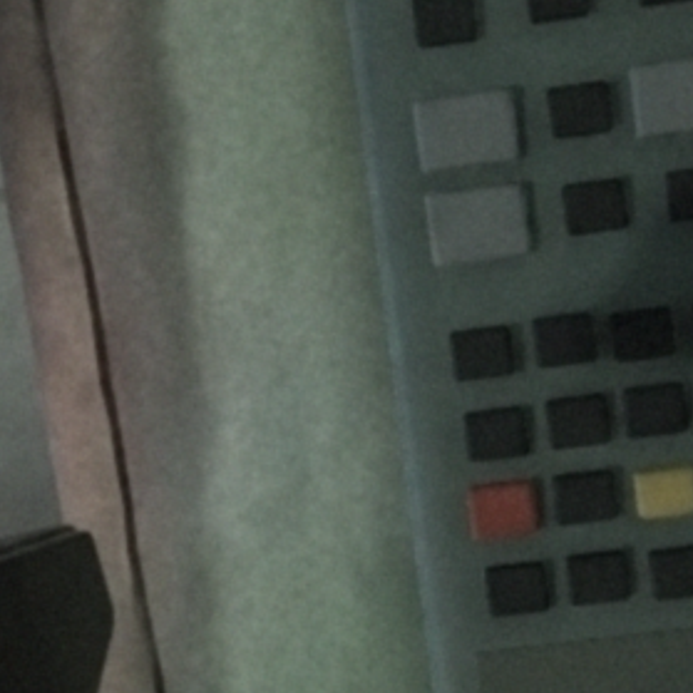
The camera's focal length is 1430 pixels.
[request] Tell me how far into the scene the remote control seen at (666, 304) sits, measured from the camera.
(A) 153 mm
(B) 1415 mm
(C) 321 mm
(D) 674 mm
[reply] A
[request] For this image, determine the depth of the spot at (493, 686).
(A) 78 mm
(B) 154 mm
[reply] B
[request] Need to know the nearer one: the spot at (597, 666) or the spot at (257, 324).
(A) the spot at (257, 324)
(B) the spot at (597, 666)
[reply] B
[request] Estimate the camera's range to the spot at (599, 259).
(A) 96 mm
(B) 154 mm
(C) 60 mm
[reply] B
